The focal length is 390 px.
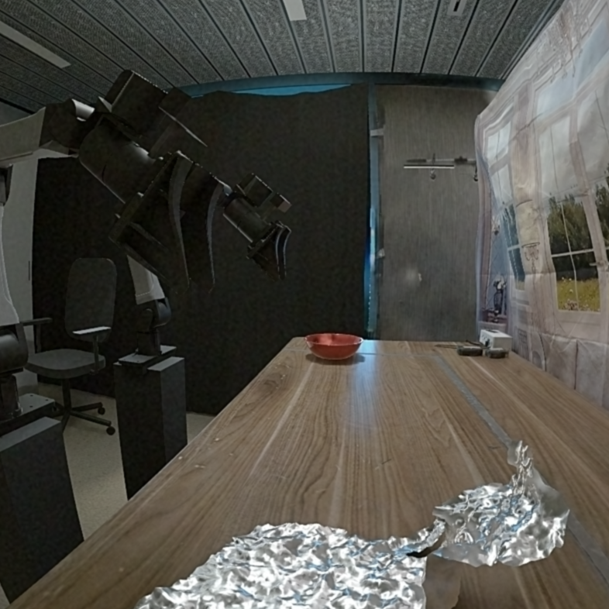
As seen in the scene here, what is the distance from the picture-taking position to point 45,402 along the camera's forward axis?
0.546 meters

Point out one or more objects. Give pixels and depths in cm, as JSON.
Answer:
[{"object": "silver aluminum foil", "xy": [310, 598], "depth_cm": 24.4}, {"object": "red bowl", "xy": [335, 346], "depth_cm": 101.9}]

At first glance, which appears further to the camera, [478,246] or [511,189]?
[478,246]

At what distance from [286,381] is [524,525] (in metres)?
0.698

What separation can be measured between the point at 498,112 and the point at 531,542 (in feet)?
4.182

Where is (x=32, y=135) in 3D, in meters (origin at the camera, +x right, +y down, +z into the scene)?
(-0.335, -0.204, 0.369)

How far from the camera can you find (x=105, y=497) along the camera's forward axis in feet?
4.995

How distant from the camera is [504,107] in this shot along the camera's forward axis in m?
1.020

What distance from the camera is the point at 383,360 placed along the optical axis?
1064mm

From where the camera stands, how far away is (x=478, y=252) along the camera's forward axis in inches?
56.41

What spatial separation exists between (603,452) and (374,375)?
21.98 inches

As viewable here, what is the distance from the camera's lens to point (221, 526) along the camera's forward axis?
0.345 m

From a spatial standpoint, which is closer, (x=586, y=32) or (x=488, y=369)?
(x=586, y=32)

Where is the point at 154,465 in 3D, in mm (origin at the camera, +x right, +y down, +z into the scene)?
(-384, 430, 921)

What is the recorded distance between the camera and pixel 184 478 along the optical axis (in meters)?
0.430

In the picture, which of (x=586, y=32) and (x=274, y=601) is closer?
(x=274, y=601)

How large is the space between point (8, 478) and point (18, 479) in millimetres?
22

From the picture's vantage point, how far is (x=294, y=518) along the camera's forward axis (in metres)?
0.368
